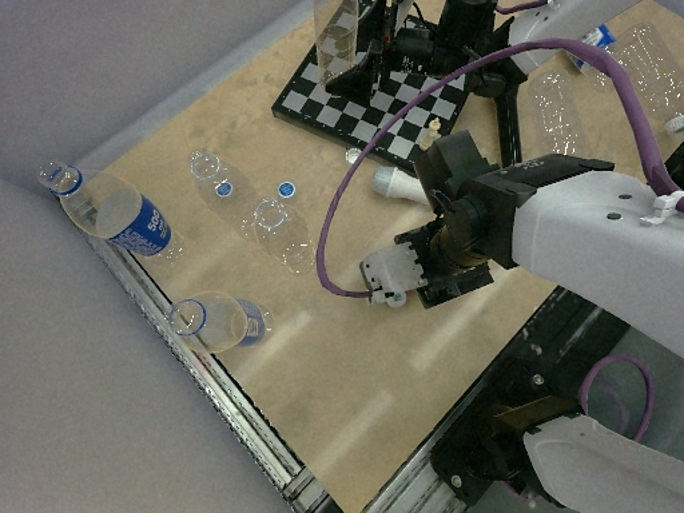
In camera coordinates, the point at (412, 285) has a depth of 362 millimeters.
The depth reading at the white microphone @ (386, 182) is 470 millimeters.
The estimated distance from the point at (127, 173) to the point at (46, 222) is 148 millimeters.
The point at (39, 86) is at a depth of 433 millimeters.
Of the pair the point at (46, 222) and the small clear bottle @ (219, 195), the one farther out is the point at (46, 222).
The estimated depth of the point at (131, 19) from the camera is 453 millimeters.
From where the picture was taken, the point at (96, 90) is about 487 millimeters away.
